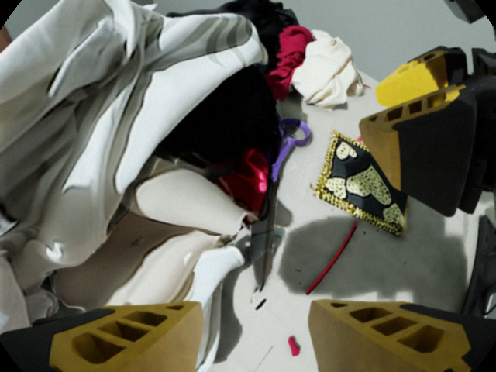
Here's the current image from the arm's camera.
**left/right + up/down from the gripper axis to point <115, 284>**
Aligning the claw with point <115, 284> in the gripper's own frame takes 98 mm left and 24 mm down.

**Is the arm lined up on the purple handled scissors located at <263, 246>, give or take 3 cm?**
Yes.

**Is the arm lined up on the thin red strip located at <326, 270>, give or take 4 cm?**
No.

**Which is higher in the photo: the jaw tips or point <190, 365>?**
In the photo, the jaw tips appear higher than point <190, 365>.

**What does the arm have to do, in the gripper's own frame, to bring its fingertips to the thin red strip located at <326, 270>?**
Move 69 mm right, 35 mm down and 91 mm forward.

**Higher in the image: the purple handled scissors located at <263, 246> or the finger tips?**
The purple handled scissors located at <263, 246> is higher in the image.

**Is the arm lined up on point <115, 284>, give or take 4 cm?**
No.

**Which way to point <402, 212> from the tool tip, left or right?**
Right, no doubt.

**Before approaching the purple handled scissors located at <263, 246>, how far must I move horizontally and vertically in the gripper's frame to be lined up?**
Go 10 mm right and 12 mm down.

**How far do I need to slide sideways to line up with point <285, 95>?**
49 mm right, more or less.

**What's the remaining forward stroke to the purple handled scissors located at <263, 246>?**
102 mm more.

